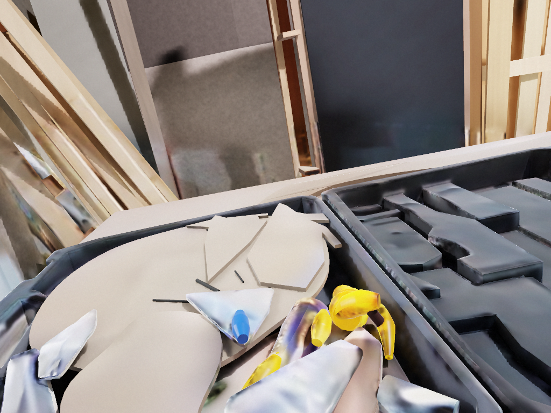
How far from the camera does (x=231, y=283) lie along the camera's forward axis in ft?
0.906

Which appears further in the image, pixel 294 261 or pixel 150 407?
pixel 294 261

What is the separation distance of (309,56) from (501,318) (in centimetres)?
153.5

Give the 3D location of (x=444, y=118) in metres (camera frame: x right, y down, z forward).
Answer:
(0.806, -0.421, 1.777)

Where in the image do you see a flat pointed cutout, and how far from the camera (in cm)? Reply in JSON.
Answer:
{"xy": [284, 240], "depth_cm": 32.5}

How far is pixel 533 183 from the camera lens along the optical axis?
0.435 metres

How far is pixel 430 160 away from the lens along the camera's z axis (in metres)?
0.631

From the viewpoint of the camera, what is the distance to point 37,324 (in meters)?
0.269

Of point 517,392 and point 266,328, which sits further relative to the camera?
point 266,328

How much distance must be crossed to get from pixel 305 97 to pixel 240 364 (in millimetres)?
1571

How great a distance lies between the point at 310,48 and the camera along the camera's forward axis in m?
1.580

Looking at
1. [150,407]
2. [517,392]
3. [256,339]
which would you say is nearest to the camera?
[517,392]

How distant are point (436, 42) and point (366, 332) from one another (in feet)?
5.885

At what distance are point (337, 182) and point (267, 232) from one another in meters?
0.285

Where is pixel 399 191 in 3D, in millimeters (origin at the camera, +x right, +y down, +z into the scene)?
(148, -18, 444)

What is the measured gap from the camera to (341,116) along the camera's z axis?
1.691m

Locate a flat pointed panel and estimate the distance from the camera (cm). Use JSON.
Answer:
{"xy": [221, 247], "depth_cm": 33.6}

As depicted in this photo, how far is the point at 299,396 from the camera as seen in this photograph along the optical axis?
158 mm

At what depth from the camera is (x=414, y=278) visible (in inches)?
10.57
